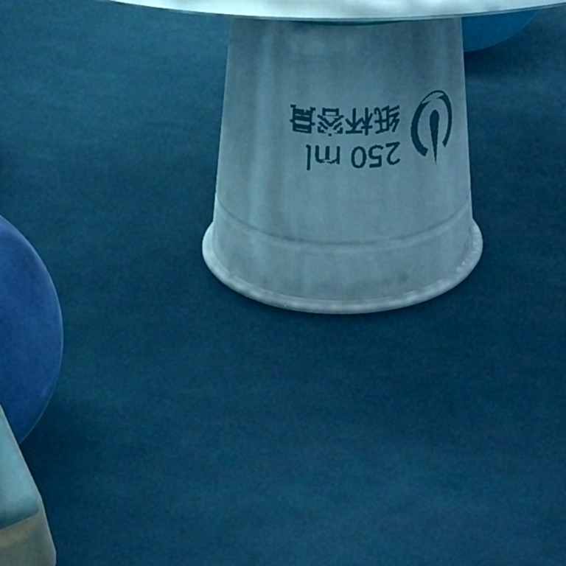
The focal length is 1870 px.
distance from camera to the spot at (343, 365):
434 millimeters
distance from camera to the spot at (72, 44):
616 millimeters
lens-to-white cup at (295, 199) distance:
446 millimeters
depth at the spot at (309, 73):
434 millimeters
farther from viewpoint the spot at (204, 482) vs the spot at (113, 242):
the spot at (113, 242)
